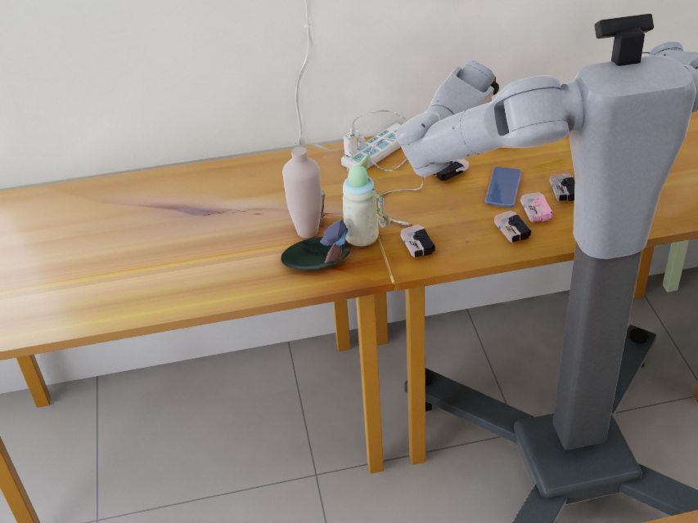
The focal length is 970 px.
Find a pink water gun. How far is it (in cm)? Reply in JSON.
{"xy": [534, 209], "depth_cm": 238.2}
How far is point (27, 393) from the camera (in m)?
2.968
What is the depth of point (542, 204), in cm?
239.6
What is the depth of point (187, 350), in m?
3.043
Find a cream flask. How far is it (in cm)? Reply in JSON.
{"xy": [358, 183], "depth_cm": 220.7}
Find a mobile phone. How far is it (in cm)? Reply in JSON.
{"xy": [502, 191], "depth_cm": 246.4}
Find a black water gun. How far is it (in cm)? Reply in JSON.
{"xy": [413, 236], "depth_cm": 230.2}
